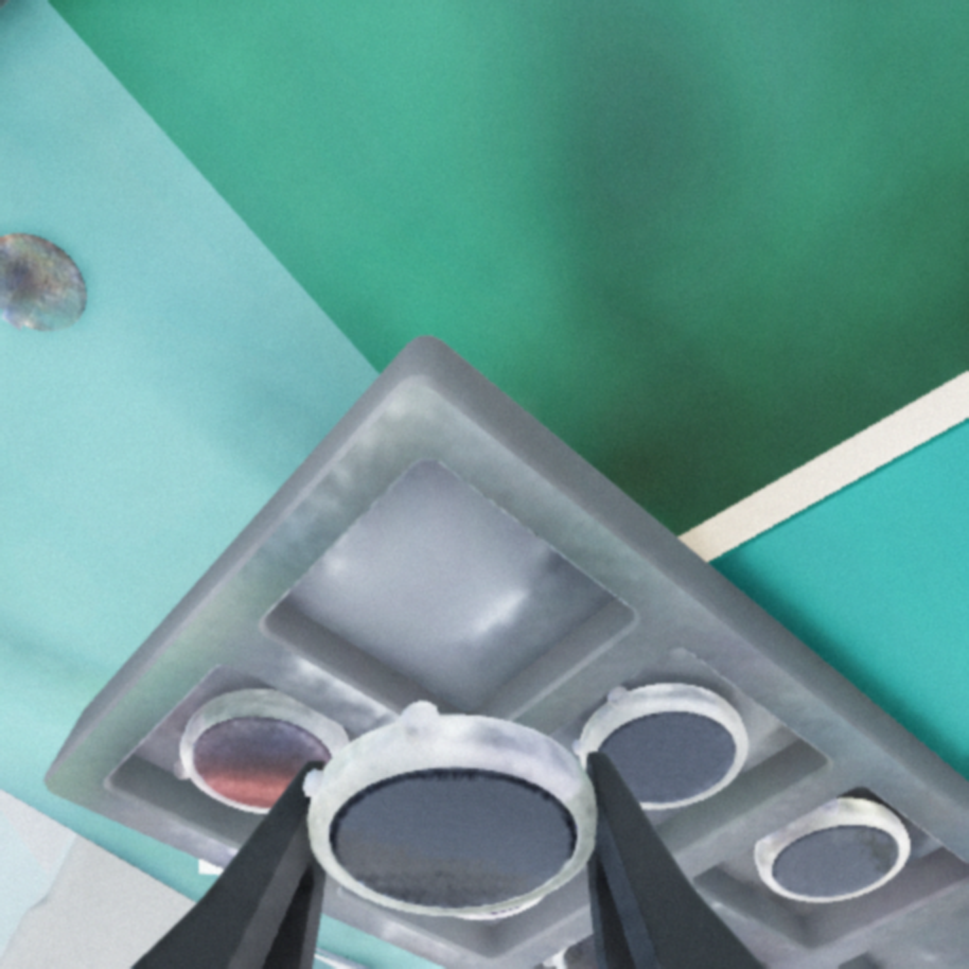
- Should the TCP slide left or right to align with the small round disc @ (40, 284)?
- I'm going with left.
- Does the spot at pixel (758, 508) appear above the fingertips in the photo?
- Yes.
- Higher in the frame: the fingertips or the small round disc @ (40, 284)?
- In the frame, the small round disc @ (40, 284) appears higher than the fingertips.
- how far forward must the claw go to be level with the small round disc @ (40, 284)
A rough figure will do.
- Roughly 8 inches ahead of the tips.
